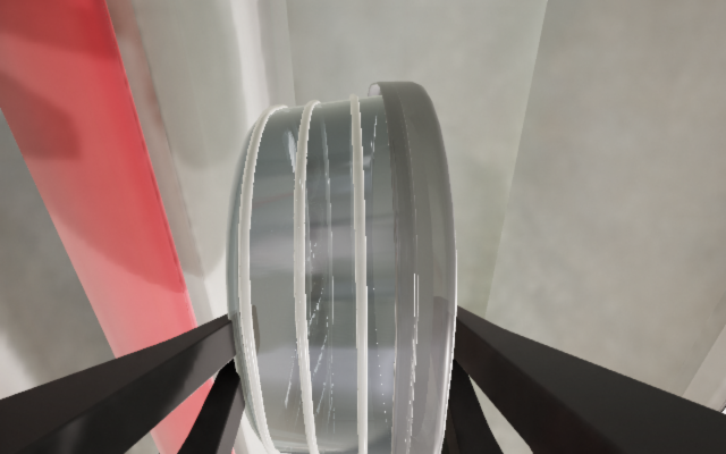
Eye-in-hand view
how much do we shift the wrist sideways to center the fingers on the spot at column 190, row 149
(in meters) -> 0.077 meters to the left
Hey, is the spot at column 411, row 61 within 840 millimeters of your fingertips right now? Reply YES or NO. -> YES
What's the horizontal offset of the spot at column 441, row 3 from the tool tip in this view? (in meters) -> 0.093 meters to the right
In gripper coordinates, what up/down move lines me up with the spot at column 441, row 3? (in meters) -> 0.154 meters up
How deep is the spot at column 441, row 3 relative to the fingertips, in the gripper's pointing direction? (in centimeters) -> around 35.7 centimeters
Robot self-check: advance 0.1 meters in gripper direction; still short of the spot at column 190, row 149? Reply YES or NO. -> NO
